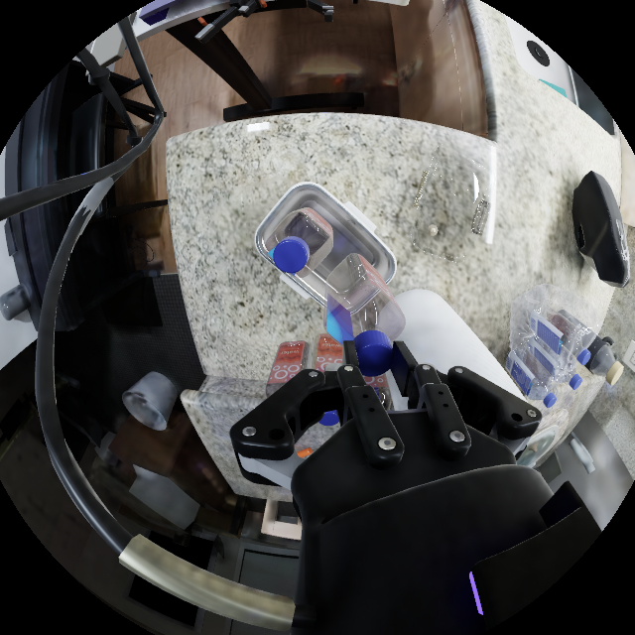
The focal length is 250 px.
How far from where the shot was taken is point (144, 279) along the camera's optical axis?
137.6 cm

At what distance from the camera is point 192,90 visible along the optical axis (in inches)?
32.66

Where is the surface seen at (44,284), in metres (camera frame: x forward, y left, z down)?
(0.582, 1.195, -0.145)

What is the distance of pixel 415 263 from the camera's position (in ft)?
1.231

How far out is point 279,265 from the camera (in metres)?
0.207

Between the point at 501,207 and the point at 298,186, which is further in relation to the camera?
the point at 501,207

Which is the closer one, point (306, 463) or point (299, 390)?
point (306, 463)

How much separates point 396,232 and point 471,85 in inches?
17.44

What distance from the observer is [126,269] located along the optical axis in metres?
1.303

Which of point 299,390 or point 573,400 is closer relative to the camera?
point 299,390

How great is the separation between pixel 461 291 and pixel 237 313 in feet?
1.353

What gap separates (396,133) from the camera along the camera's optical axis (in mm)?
282

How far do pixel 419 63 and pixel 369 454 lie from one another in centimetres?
108.3

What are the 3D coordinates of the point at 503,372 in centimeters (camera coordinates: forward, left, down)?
(20.2, -19.5, 5.8)

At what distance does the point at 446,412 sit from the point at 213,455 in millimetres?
598

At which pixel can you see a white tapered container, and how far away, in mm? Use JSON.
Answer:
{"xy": [157, 405], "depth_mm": 1528}

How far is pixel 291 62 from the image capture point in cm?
77.0

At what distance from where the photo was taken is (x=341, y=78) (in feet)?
2.679
